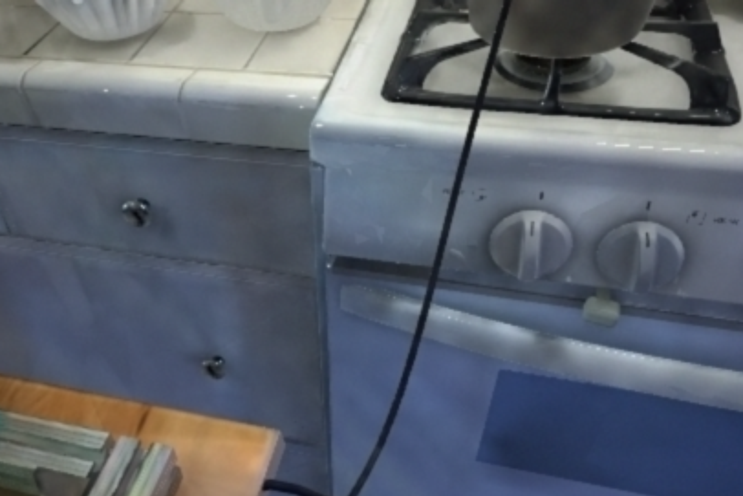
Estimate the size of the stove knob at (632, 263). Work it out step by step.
True span ≈ 5.2 cm
Opposite edges: (613, 283), (667, 229)
Span in pixels = √((667 − 613)² + (283 − 229)²) = 76 px
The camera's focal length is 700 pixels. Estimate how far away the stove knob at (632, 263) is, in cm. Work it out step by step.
Distance = focal length × true span ÷ span in pixels = 700 × 5.2 ÷ 76 = 47.9 cm
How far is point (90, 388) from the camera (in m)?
1.001
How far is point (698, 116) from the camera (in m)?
0.500
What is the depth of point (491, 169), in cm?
51.6
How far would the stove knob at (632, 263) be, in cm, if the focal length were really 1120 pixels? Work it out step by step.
Distance = focal length × true span ÷ span in pixels = 1120 × 5.2 ÷ 76 = 76.6 cm
